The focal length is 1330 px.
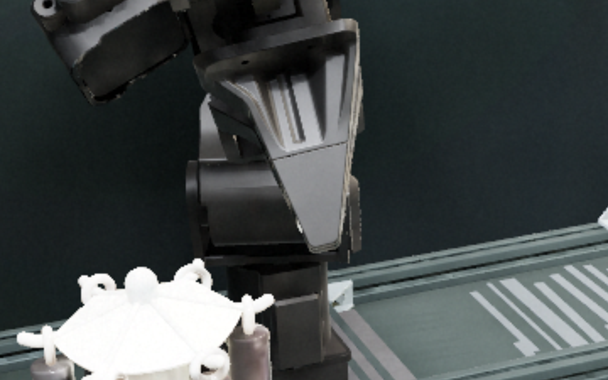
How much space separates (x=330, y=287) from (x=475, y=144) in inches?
6.52

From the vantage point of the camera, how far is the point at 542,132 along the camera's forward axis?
0.972 meters

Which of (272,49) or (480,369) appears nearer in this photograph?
(272,49)

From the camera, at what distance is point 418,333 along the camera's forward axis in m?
0.861

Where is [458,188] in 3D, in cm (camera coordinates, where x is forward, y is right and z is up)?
(97.9, 11.4, 0.1)

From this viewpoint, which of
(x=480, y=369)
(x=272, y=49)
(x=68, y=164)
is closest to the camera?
(x=272, y=49)

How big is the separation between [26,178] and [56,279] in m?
0.084

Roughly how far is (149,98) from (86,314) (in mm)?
469

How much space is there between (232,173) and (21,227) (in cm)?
26.2

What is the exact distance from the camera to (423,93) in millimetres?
936

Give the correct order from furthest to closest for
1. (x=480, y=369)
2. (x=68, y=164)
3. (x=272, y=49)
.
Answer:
(x=68, y=164)
(x=480, y=369)
(x=272, y=49)

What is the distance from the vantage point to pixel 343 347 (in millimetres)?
753

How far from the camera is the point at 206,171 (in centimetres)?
68.7

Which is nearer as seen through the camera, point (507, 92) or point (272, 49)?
point (272, 49)

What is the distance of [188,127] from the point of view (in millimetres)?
931

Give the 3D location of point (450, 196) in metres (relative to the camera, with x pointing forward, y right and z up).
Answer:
(0.980, 0.108, -0.005)

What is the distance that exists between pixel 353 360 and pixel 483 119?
249mm

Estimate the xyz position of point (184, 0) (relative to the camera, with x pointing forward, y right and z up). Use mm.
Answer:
(438, -39, 62)

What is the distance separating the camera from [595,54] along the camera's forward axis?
957 millimetres

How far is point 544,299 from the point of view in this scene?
0.898m

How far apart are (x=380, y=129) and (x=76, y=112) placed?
0.214m

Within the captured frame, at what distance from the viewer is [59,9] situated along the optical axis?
18.80 inches

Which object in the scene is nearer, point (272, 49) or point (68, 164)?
point (272, 49)
